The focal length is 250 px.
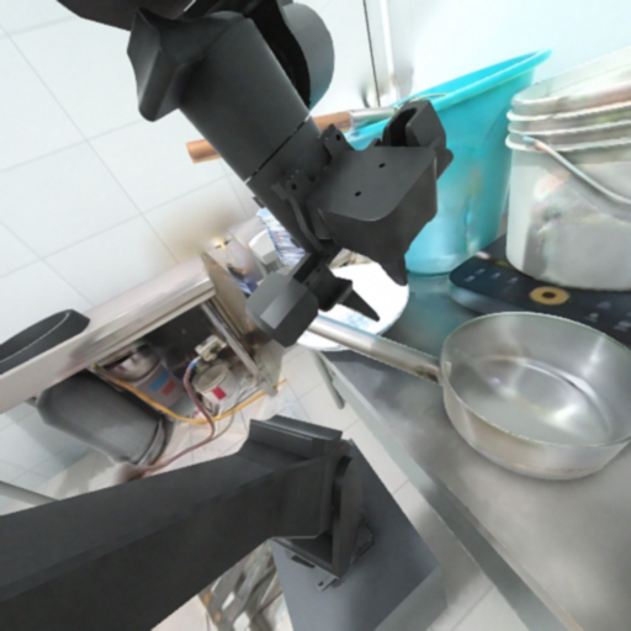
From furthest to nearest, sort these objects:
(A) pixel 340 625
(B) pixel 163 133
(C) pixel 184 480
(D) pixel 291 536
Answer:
(B) pixel 163 133 → (A) pixel 340 625 → (D) pixel 291 536 → (C) pixel 184 480

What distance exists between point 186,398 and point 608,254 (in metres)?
1.914

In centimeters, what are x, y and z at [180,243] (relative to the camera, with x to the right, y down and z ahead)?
(-71.1, -38.0, 129.3)

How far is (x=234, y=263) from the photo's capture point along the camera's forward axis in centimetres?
146.2

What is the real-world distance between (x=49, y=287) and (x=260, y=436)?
153.2cm

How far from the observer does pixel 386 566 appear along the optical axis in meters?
0.230

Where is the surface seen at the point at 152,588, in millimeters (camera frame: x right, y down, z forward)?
(-55, 91, 82)

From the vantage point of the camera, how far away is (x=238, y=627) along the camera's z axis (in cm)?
61.7

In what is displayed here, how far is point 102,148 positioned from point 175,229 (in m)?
0.387

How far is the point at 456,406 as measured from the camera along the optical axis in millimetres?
253

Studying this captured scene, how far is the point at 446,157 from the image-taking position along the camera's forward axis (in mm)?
119

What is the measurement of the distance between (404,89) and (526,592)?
4.016ft

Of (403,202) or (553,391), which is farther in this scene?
(553,391)

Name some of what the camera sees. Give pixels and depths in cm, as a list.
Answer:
- steel pot [567,411]: 27.1 cm

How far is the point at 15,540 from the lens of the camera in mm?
69

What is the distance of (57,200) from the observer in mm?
1025

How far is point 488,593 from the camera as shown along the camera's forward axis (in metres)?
0.655

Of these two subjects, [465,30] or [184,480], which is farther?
[465,30]
